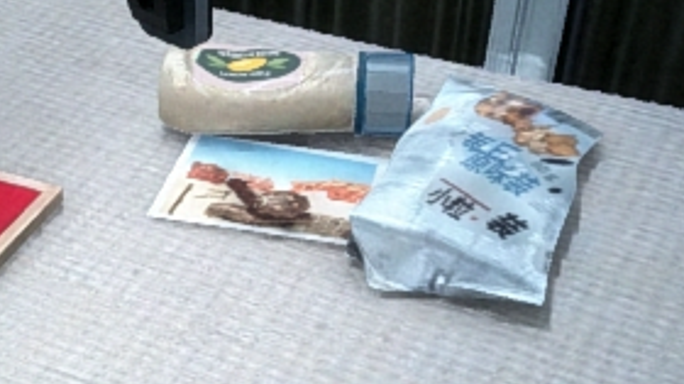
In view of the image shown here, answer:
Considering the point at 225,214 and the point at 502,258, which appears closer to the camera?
the point at 502,258

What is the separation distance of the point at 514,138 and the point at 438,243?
110mm

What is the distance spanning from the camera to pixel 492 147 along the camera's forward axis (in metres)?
0.767

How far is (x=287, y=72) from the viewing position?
2.677 feet

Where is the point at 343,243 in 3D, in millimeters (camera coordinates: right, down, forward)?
(0, 28, 740)

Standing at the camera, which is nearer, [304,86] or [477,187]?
[477,187]

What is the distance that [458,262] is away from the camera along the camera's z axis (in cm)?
70.1

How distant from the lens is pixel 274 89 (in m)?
0.807

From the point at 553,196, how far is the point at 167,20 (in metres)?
0.443

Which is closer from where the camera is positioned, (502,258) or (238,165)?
(502,258)

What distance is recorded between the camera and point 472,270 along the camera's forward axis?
0.701m

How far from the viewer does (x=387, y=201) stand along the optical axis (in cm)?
72.0

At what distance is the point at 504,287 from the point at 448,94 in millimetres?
173

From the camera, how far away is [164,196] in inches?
30.21

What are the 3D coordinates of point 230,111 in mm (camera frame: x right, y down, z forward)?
(-66, -48, 800)

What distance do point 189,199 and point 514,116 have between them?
7.69 inches

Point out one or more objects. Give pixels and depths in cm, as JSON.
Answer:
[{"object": "snack bag", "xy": [465, 199], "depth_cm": 72.8}, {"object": "mayonnaise bottle", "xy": [250, 81], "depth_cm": 80.9}, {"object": "photo card", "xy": [318, 194], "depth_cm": 77.9}]

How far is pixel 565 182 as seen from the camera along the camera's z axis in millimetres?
773
